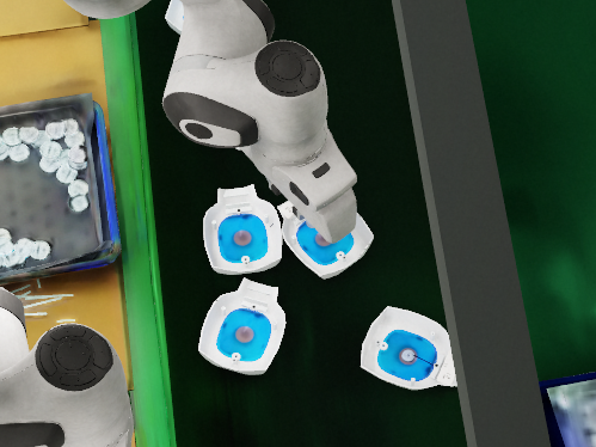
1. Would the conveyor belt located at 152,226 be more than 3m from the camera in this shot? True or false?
false
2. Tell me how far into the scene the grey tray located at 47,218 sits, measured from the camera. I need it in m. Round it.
2.4m
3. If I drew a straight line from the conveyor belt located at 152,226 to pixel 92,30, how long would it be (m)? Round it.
0.3m
